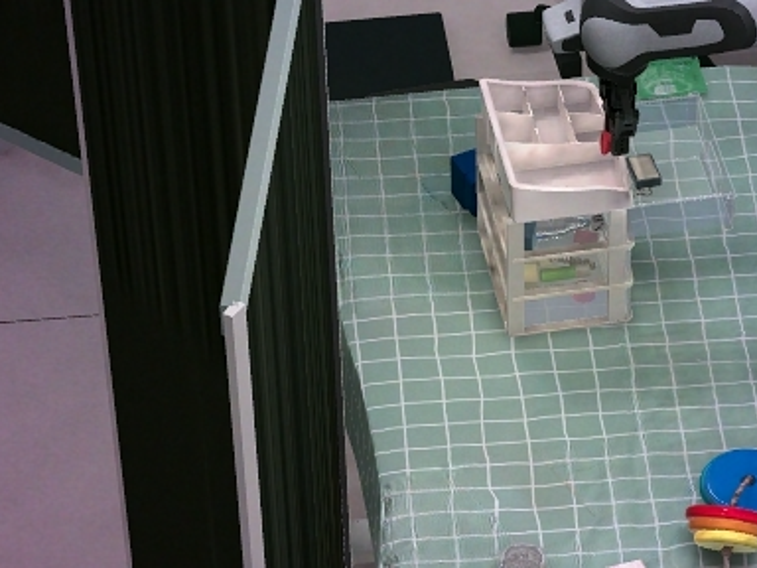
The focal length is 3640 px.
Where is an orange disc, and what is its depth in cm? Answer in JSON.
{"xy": [708, 523], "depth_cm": 418.0}
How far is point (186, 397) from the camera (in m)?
4.096
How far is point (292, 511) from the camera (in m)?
3.345
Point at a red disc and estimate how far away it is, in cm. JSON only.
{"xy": [724, 513], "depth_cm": 417.6}
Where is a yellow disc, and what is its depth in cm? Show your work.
Location: (728, 539)
Edges: (704, 546), (756, 551)
Size in pixels = √((756 − 704)² + (551 − 546)²) = 52 px
Real size ≈ 6.1 cm
Distance from the camera = focal length × real size ÷ size in pixels = 3640 × 6.1 ÷ 52 = 427.0 cm
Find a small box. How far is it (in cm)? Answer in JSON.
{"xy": [647, 176], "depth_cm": 452.4}
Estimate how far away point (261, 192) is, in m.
2.955
